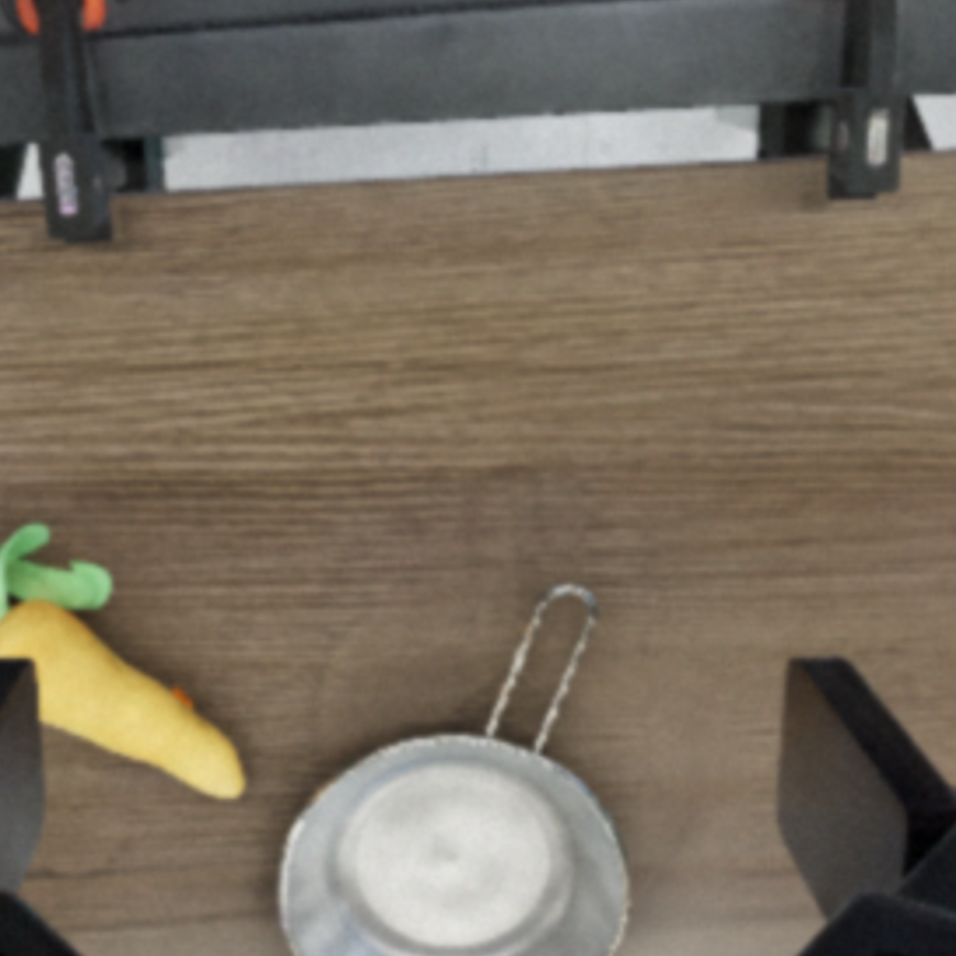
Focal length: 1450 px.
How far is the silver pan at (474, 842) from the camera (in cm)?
55.5
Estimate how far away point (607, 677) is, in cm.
56.7
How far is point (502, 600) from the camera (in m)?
0.56
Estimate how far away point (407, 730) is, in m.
0.57
